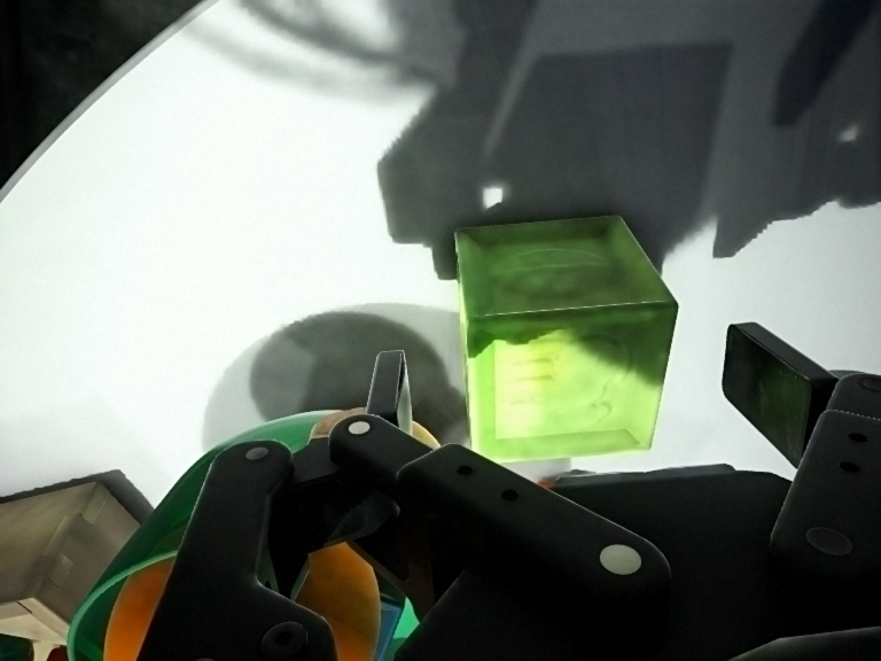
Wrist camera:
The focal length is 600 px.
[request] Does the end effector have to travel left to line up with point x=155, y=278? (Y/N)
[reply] Y
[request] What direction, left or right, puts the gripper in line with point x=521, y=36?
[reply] left
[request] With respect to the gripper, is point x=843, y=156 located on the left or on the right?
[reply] right
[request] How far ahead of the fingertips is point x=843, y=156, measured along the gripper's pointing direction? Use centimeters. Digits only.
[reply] 3
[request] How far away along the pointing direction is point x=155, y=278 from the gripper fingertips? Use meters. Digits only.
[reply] 0.04
